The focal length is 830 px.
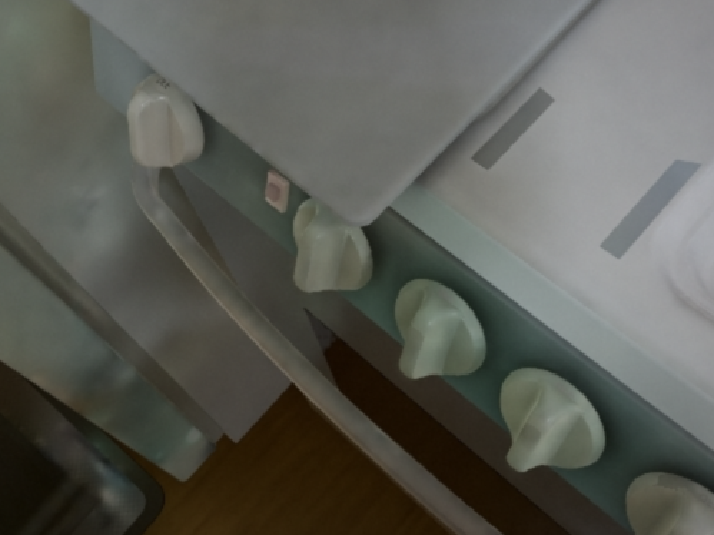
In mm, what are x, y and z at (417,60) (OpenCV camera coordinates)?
(28, -98, 392)

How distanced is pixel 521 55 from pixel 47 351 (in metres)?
0.52

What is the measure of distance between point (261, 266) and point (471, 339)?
31.7 cm

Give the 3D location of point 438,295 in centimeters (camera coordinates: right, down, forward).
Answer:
(3.8, 1.3, 39.0)

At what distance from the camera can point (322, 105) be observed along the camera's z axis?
38.7cm

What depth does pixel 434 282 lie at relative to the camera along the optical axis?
15.56 inches

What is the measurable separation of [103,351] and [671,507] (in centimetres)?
58.7

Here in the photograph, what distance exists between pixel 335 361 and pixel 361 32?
1.314 feet

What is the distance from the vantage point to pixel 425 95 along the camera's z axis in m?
0.38

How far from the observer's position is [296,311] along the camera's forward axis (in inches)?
27.86

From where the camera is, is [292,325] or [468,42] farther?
[292,325]

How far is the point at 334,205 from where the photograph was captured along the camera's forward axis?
0.36m

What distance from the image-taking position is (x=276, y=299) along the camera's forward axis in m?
0.74

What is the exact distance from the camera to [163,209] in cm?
55.6

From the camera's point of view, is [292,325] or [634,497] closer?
[634,497]

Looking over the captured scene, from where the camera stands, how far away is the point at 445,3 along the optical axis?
40.6cm

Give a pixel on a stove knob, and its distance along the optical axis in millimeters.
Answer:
(442, 325), 387 millimeters

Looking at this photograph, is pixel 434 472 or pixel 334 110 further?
pixel 434 472
